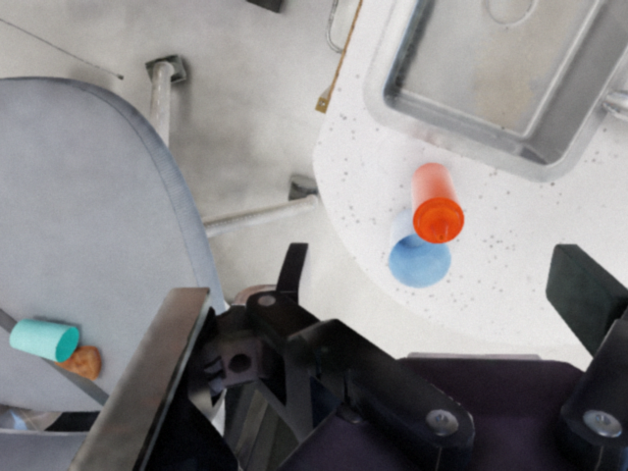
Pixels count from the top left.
(1) Tell me: the dark grey strip at (x=1, y=319) or the red sauce bottle at (x=436, y=226), which is nearer the camera?
Solution: red sauce bottle
(2) I'd like to know which is nearer the camera: the teal cup at (x=38, y=340) or the point at (x=172, y=435).
Solution: point at (x=172, y=435)
(3) depth from camera for the point at (x=444, y=438)
Measure in centimeters.
Solution: 6.8
(4) Need the camera-distance difference: the point at (x=326, y=13) minus the point at (x=299, y=338). Measure in centimeters.
Solution: 74.5
(5) From this vantage point, how far off is the point at (x=272, y=139) (centimeters)?
Solution: 94.9
(6) The point at (x=430, y=35) is less than 90 centimeters from camera, true? Write 1 for yes and 0 for no.
Solution: 1
(7) Quick one: depth of the point at (x=227, y=63) (centimeters)?
Solution: 89.7
(8) Any idea how far the teal cup at (x=38, y=340) is from the red sauce bottle at (x=436, y=226) (centimeters)?
Solution: 55.4
